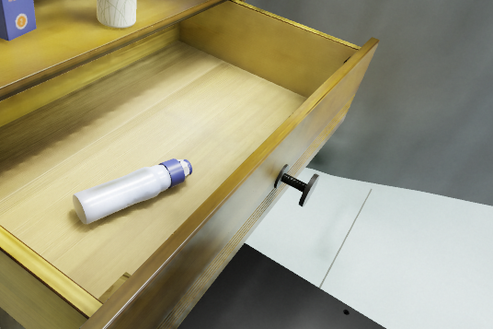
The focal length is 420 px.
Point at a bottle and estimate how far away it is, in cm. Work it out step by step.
Position in the image: (119, 195)
Opposite edges: (75, 210), (170, 175)
Apparent size = sqrt((170 - 75)**2 + (210 - 175)**2) = 101 px
True size ~ 10.8 cm
Depth = focal length * true size / apparent size = 420 * 10.8 / 101 = 44.9 cm
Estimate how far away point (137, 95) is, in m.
0.62
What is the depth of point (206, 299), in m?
0.66
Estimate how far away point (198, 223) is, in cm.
30.3
